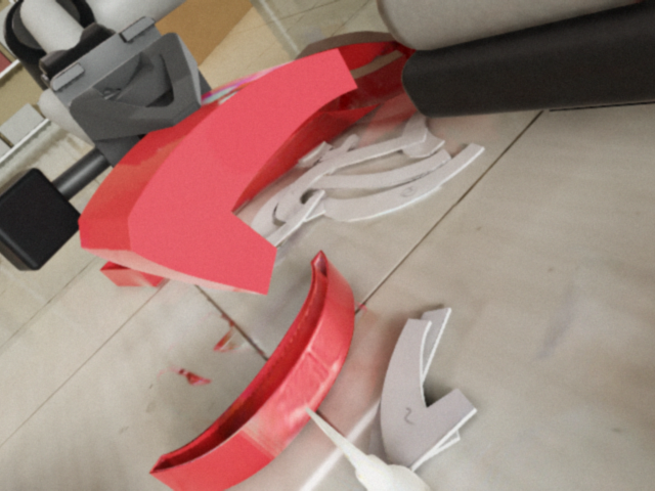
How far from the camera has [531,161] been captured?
1.697 feet

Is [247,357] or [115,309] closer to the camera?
[247,357]

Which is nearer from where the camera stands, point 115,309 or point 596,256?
point 596,256

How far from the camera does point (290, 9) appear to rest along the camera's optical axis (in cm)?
186.9

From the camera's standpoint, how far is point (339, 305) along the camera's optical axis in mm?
488

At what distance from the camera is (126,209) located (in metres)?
0.199

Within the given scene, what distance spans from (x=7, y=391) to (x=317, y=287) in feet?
2.205

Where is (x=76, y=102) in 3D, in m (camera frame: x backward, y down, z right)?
(-0.269, -0.069, -0.122)

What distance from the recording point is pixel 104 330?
835 mm

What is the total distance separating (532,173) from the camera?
50.4cm

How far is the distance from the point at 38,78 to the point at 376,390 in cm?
34.3

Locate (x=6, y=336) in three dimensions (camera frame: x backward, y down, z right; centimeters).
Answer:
(-112.9, 18.5, -65.3)

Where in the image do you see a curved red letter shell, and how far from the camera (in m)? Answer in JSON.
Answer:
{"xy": [321, 336], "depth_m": 0.455}

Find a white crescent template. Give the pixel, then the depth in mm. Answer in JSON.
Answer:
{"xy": [338, 207], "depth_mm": 667}

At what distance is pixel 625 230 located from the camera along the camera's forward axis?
0.398 metres

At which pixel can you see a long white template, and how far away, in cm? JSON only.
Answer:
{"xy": [360, 182], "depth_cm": 67.8}

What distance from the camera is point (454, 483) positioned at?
338 mm

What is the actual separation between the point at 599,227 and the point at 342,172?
1.239 ft

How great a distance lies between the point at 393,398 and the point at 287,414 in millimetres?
87

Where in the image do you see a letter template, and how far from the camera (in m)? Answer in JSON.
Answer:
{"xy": [402, 387], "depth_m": 0.406}

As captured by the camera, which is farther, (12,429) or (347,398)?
(12,429)
